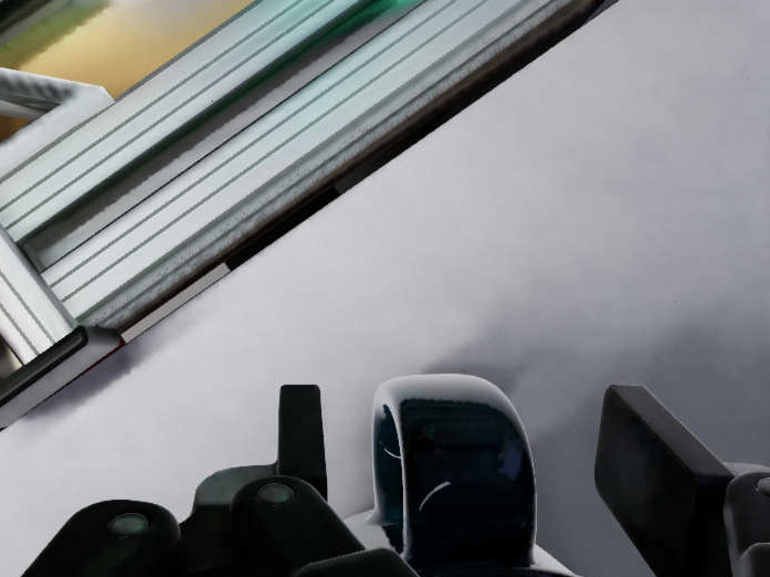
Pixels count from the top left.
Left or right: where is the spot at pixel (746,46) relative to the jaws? Right.
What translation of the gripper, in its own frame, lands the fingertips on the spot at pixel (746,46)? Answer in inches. Right 3.9 inches, up 2.7 inches and forward 4.0 inches.
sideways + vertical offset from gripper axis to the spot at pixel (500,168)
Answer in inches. Right 1.1 inches and up 1.4 inches.
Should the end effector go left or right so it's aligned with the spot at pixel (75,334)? Left.
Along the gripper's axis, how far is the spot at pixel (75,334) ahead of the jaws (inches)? ~1.5 inches.
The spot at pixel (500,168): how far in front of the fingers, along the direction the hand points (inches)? ~3.5 inches.
